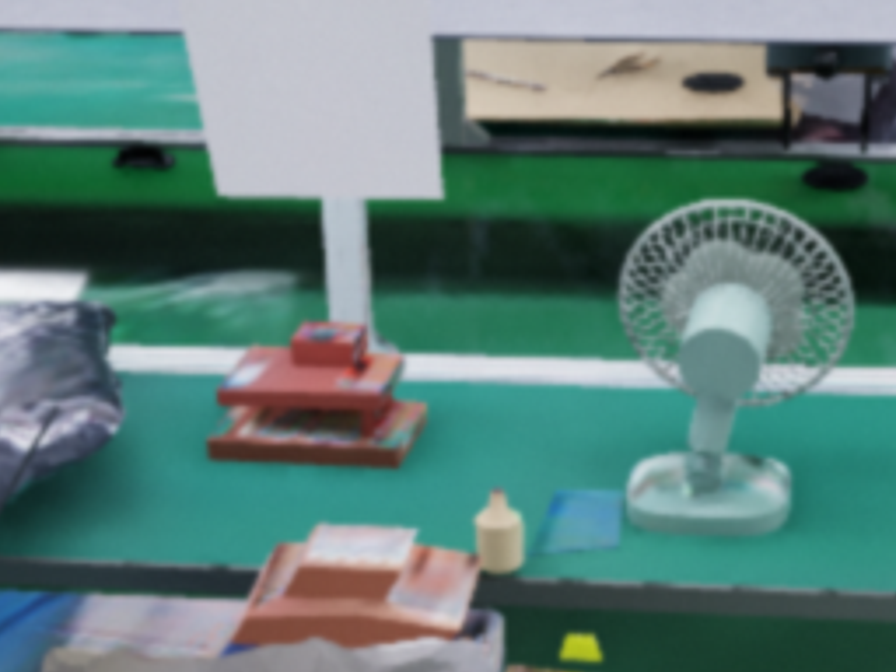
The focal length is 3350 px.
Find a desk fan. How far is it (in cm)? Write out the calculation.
Pixel: (719, 491)
Edges: (736, 200), (736, 535)
Size in the image = 535 − 200 = 335 px
True size ≈ 33.7 cm
Depth = focal length × true size / size in the image = 3350 × 33.7 / 335 = 337.0 cm
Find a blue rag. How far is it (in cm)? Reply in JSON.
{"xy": [596, 526], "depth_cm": 337.8}
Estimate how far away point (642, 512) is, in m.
3.37
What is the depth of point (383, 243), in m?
4.08
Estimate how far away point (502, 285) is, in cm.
394.8
